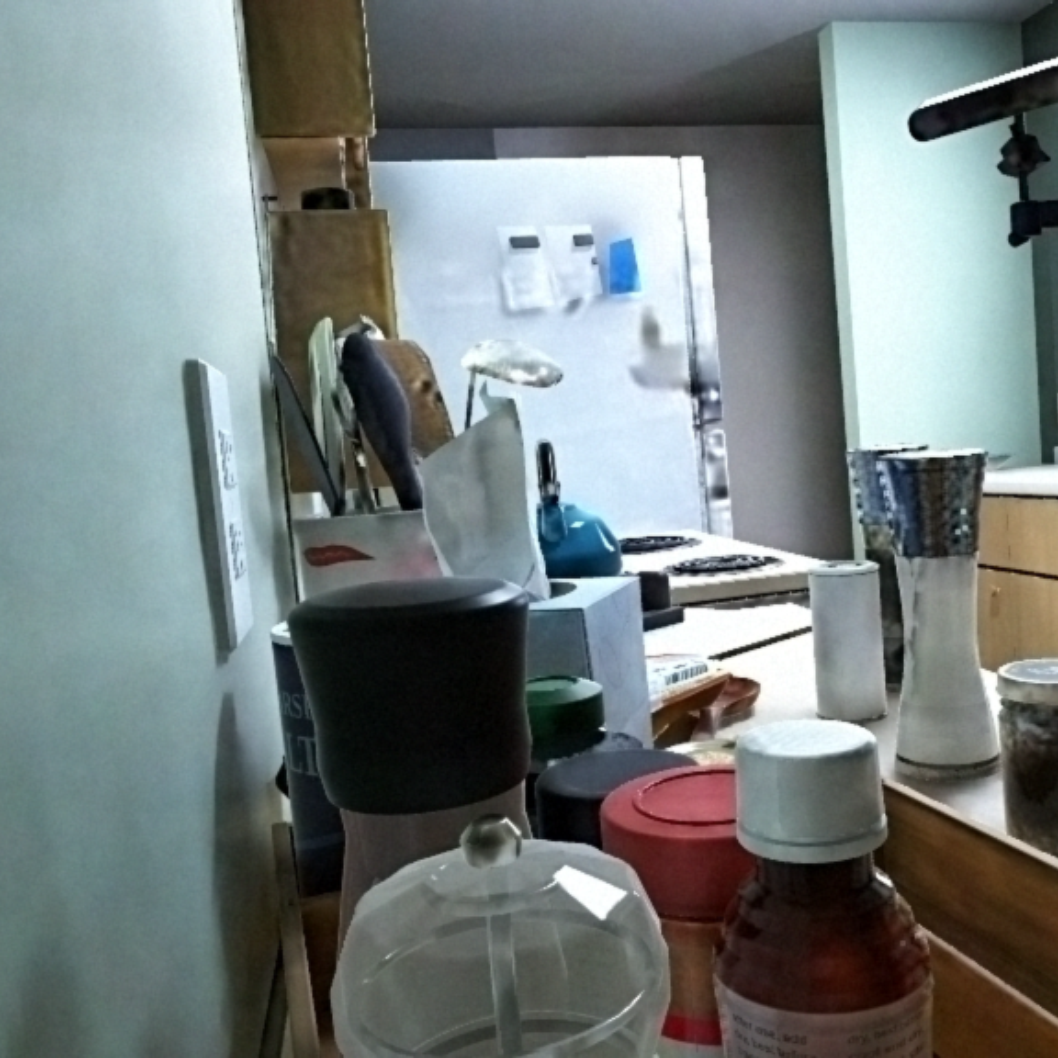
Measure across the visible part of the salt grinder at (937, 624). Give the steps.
Real size ≈ 19.1 cm
Edges: (930, 450), (945, 780)
Size in pixels = √((945 - 930)² + (780 - 450)²) = 330 px
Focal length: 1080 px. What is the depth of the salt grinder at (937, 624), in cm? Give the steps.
Depth = focal length × real size / size in pixels = 1080 × 19.1 / 330 = 62.5 cm
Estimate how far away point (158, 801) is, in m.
0.292
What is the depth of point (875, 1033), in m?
0.195
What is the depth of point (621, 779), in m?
0.303
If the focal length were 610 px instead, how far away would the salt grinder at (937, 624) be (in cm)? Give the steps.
Depth = focal length × real size / size in pixels = 610 × 19.1 / 330 = 35.3 cm
